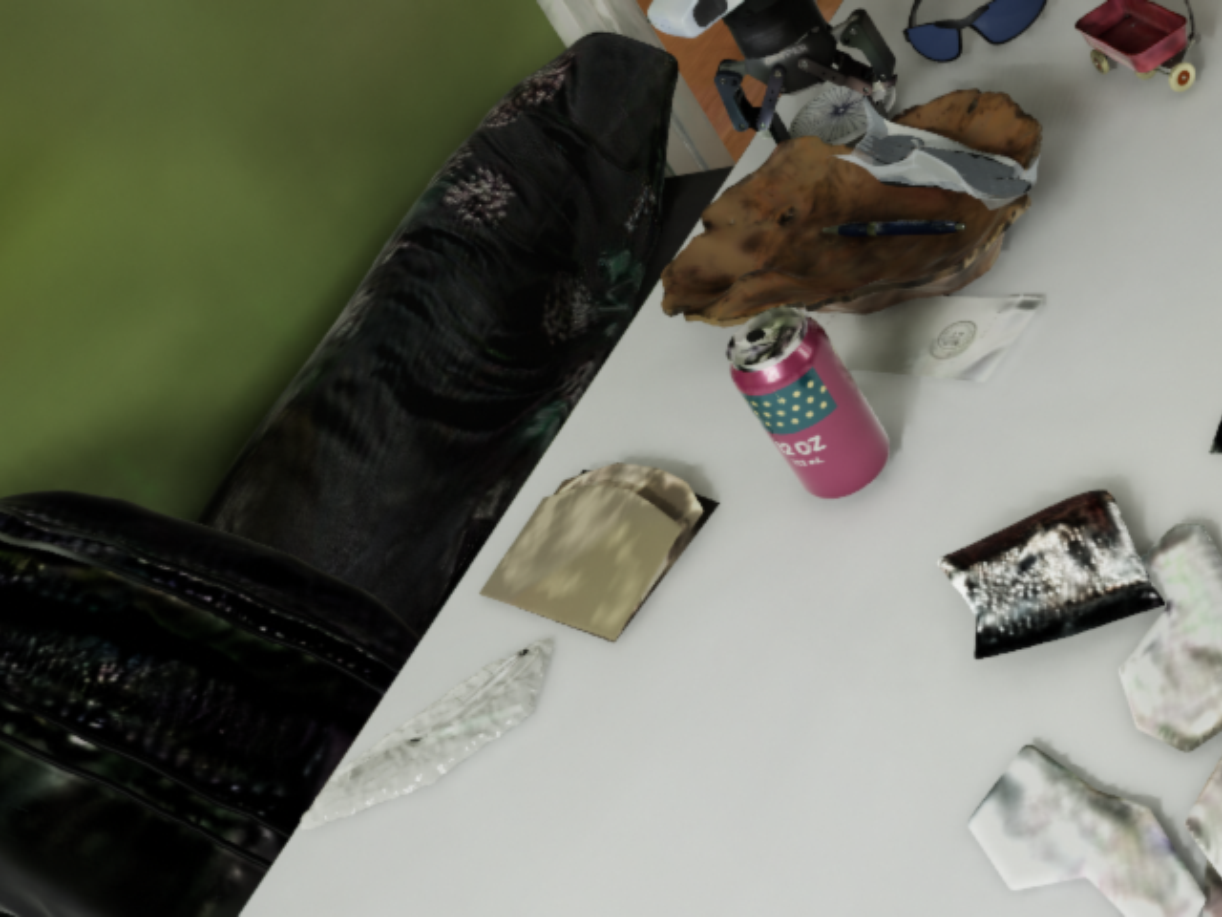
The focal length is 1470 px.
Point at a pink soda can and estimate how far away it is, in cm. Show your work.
Position in the image: (779, 390)
Edge pixels: (752, 317), (865, 487)
Size in pixels = sqrt((865 - 752)**2 + (487 - 317)**2) = 204 px
True size ~ 13.1 cm
Depth = focal length * true size / size in pixels = 1470 * 13.1 / 204 = 94.4 cm
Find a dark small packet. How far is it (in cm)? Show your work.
Position in the image: (1072, 585)
Edge pixels: (972, 607), (1134, 544)
Size in pixels = sqrt((1134 - 972)**2 + (607 - 544)**2) = 174 px
True size ~ 9.2 cm
Depth = focal length * true size / size in pixels = 1470 * 9.2 / 174 = 77.7 cm
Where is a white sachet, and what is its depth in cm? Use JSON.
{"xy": [1089, 824], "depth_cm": 69.3}
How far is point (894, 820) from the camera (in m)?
0.759
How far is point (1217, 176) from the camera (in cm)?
100.1
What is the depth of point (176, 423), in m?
1.573
